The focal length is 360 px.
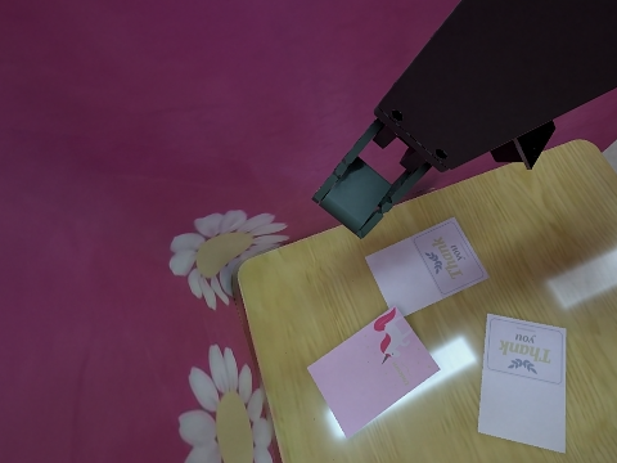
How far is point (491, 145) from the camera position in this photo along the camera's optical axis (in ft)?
0.380

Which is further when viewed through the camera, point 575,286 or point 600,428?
point 575,286

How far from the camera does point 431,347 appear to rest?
44.8cm

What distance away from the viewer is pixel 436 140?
13.3 cm

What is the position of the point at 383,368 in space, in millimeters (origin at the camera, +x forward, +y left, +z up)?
(450, -97, -174)

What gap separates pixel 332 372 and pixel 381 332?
0.080m

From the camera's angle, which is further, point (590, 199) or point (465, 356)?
point (590, 199)

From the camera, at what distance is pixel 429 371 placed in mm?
436

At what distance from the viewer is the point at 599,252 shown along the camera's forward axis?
0.445 m

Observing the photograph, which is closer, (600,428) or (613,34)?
(613,34)

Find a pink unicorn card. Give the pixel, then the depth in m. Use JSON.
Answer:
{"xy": [364, 358], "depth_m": 0.459}

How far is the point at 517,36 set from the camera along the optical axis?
0.082m

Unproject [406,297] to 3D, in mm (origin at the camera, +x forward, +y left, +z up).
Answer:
(474, -134, -89)

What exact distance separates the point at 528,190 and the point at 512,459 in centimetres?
34.5

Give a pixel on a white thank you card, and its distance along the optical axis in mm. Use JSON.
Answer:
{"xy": [423, 275], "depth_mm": 480}

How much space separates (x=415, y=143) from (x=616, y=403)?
1.518 feet

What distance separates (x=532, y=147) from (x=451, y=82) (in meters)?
0.077

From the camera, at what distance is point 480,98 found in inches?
4.07

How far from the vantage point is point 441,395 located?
427 millimetres
